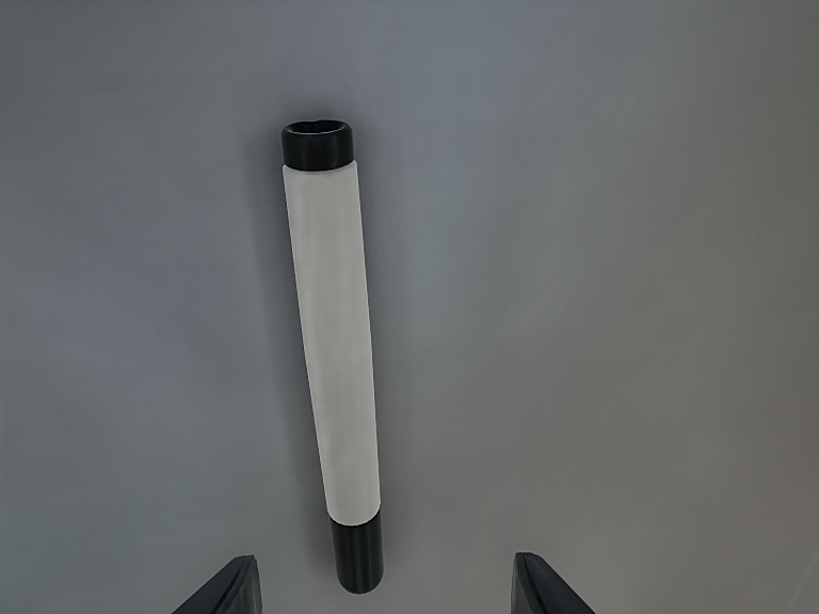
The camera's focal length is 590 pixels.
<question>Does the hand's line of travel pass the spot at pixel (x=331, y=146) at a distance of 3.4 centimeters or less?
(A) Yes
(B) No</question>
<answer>(B)</answer>
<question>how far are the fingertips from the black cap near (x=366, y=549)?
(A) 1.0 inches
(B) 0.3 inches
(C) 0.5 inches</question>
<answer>(A)</answer>
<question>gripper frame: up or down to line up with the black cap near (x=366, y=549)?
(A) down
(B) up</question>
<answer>(A)</answer>
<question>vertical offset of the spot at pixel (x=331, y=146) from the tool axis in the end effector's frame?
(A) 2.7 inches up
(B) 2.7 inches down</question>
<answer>(A)</answer>
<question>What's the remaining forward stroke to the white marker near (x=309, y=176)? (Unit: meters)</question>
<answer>0.008 meters</answer>
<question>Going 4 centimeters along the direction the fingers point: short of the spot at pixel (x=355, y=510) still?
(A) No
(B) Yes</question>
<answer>(A)</answer>
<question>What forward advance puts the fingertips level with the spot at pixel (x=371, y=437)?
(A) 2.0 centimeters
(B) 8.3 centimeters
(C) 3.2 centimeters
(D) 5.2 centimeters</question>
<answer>(A)</answer>
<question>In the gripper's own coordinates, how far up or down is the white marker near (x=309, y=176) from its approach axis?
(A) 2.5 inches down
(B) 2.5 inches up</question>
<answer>(B)</answer>
